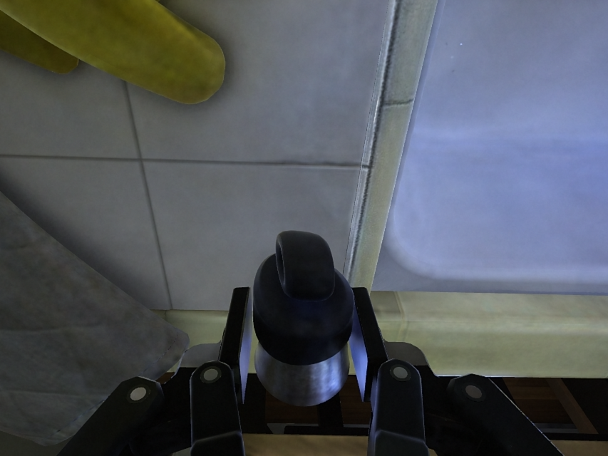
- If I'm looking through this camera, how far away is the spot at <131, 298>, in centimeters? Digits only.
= 20.6
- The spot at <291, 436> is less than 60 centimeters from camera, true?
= yes
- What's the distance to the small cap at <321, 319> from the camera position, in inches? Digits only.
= 4.8
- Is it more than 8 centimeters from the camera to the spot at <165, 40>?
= yes
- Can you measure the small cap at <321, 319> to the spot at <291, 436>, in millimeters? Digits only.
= 303
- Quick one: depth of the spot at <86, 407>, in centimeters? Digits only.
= 22.1
